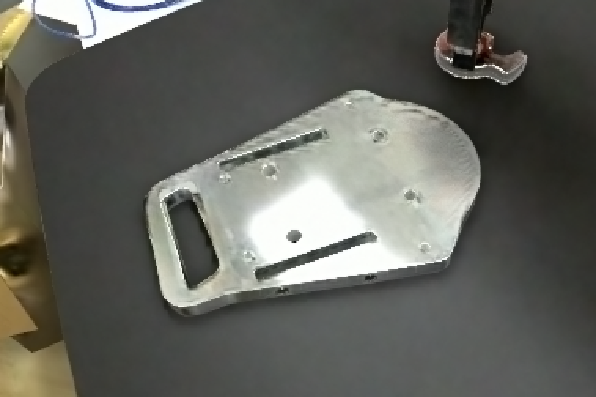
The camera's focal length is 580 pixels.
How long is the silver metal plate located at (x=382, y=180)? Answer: Maybe 28 centimetres.
